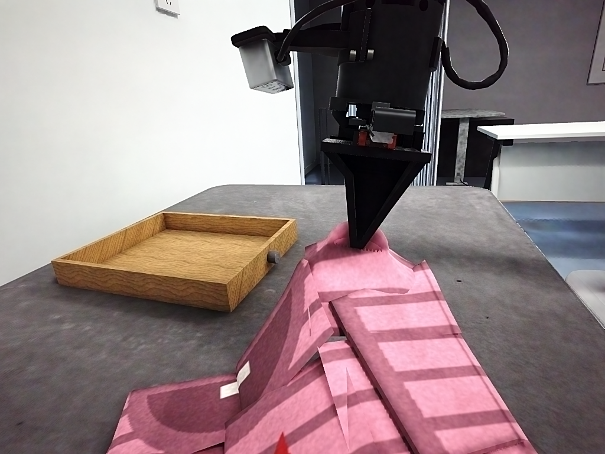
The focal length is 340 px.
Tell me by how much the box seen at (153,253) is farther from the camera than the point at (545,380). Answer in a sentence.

The difference in camera distance, the box seen at (153,253) minus the point at (545,380), is 11.5 inches.

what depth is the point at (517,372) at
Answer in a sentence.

The camera sees the point at (517,372) at a depth of 11.7 inches.

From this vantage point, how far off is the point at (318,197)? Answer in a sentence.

The depth of the point at (318,197) is 34.3 inches.

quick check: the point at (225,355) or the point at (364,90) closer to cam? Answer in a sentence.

Between the point at (225,355) and the point at (364,90), the one more in the foreground is the point at (364,90).

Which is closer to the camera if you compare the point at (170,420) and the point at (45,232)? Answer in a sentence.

In the depth comparison of the point at (170,420) and the point at (45,232), the closer one is the point at (170,420).

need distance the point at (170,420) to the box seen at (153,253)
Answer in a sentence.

The point at (170,420) and the box seen at (153,253) sit about 15.3 inches from each other.

